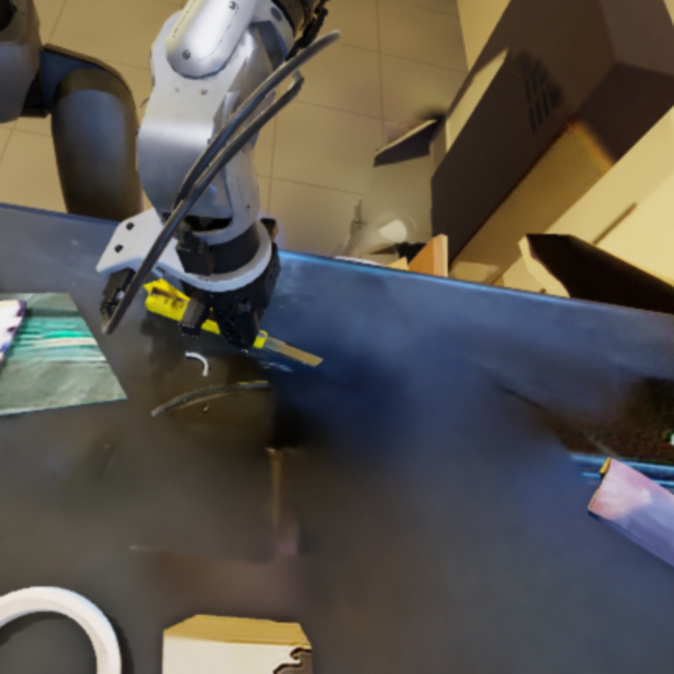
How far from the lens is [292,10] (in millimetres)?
305

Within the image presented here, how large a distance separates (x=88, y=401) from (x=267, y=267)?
0.165m

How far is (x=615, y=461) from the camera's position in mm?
502

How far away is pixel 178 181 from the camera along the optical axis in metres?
0.284

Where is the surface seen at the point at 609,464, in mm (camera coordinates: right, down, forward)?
(227, 107, 499)

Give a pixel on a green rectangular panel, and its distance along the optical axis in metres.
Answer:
(75, 368), 0.408 metres

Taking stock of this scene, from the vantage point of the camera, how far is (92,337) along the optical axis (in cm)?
42.3

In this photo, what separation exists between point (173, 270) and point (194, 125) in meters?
0.107

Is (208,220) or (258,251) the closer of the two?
(208,220)

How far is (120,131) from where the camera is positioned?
61.6cm

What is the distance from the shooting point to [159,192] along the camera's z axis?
11.48 inches

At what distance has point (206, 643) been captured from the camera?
34.9 cm

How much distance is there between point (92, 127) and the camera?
603 mm

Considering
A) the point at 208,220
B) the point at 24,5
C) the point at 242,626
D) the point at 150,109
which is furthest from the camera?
the point at 24,5

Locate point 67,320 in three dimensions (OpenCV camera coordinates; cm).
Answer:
(-20.7, -1.3, 42.4)

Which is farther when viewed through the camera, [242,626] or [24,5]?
[24,5]

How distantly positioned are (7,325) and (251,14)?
0.275m

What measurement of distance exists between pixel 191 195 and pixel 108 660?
0.871 ft
